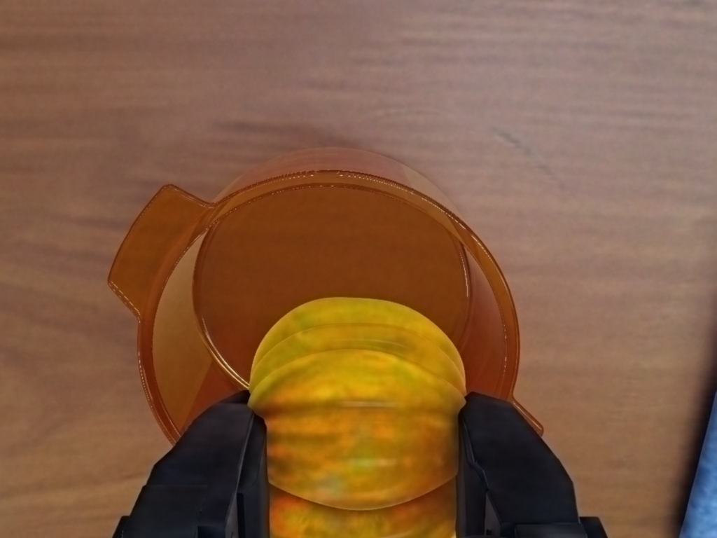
the spot at pixel (x=610, y=99) observed depth	8.5 in
camera depth of the spot at pixel (x=351, y=389)	6.1 in
distance camera to the spot at pixel (x=252, y=68)	8.4 in
distance from the spot at pixel (x=702, y=32) to the spot at pixel (x=351, y=389)	5.1 in
the spot at pixel (x=85, y=467) distance from the spot at pixel (x=610, y=99)	7.0 in
the spot at pixel (x=702, y=32) depth (from camera)	8.3 in
the spot at pixel (x=528, y=303) ↔ the spot at pixel (x=337, y=113) distance	2.8 in
camera proximity the spot at pixel (x=337, y=113) vs the spot at pixel (x=85, y=467)	The spot at pixel (x=337, y=113)
